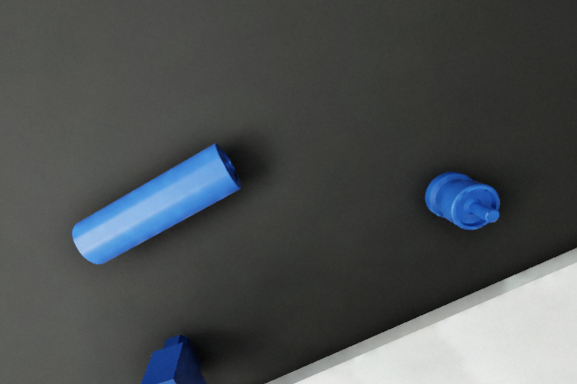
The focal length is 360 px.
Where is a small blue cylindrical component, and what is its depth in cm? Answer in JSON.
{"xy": [466, 204], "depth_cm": 9.8}
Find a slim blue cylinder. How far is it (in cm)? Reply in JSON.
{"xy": [121, 220], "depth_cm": 10.0}
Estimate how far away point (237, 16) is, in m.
0.095
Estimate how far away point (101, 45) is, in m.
0.098
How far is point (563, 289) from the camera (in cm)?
11.6
